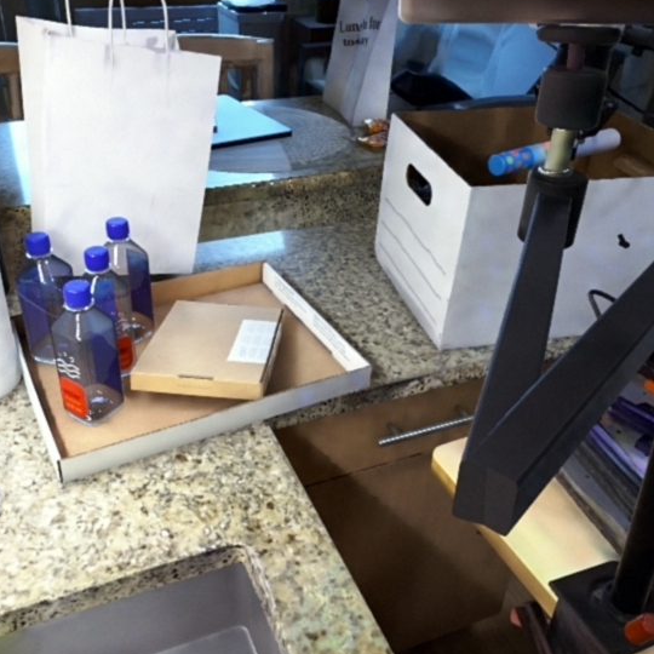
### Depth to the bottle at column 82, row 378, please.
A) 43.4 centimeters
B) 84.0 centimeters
B

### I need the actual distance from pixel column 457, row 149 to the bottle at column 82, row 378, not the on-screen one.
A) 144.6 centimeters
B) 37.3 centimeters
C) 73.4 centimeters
C

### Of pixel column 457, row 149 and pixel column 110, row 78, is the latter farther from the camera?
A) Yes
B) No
B

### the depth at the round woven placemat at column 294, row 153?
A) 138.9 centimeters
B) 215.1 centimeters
A

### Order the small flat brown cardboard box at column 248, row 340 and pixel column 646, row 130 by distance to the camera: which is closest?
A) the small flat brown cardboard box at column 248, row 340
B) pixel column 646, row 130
A

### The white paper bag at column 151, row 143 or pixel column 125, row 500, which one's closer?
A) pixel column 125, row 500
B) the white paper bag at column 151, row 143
A

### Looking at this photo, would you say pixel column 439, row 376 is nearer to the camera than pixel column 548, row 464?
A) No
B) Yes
A

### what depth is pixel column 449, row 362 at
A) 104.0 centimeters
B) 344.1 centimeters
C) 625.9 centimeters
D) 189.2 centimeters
A

